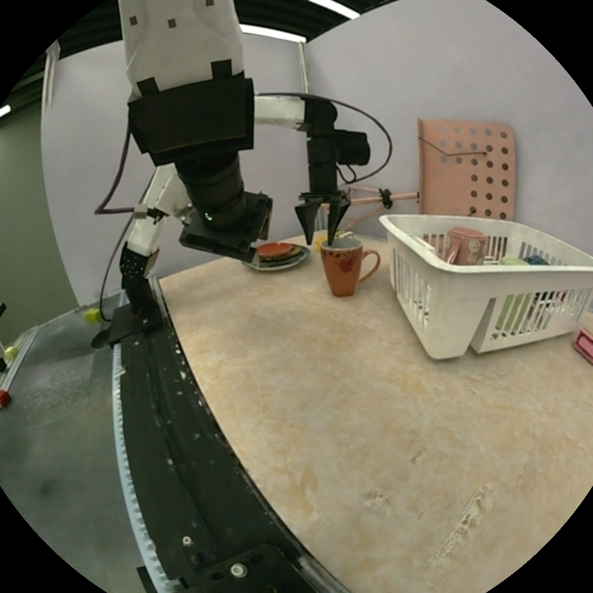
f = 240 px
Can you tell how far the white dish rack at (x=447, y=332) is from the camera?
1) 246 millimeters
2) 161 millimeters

1

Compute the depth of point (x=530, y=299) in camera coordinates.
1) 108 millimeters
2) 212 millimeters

2

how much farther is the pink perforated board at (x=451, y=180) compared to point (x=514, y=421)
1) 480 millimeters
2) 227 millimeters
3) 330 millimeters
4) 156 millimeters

3

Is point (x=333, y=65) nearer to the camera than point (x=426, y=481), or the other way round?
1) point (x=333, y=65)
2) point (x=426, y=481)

2

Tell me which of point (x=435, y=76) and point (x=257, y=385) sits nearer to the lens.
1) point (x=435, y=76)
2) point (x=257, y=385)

2

